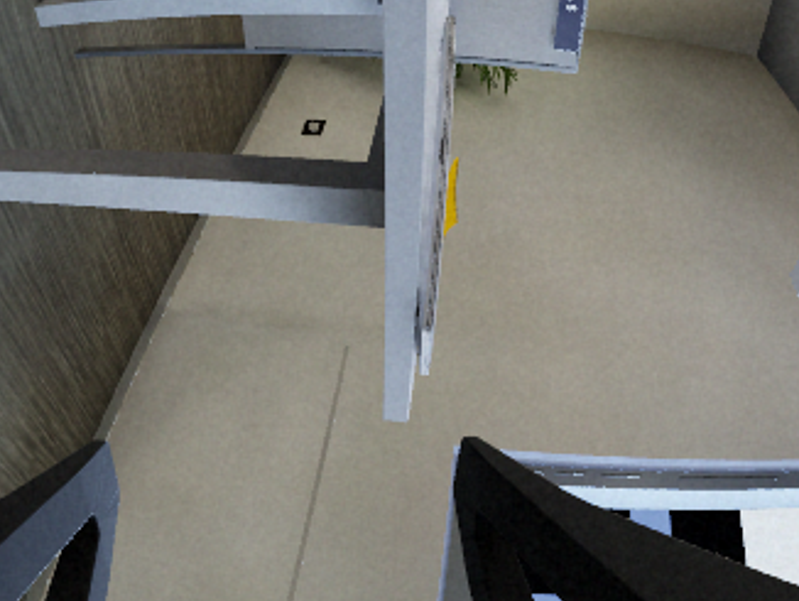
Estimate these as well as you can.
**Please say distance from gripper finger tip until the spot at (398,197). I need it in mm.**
317 mm.

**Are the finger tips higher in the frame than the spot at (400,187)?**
No.

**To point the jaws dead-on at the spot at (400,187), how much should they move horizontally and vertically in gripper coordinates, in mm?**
Right: 75 mm, down: 33 mm.

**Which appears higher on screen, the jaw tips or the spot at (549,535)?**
The jaw tips.

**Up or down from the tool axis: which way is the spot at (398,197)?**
Down.

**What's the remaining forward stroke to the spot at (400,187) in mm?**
302 mm.

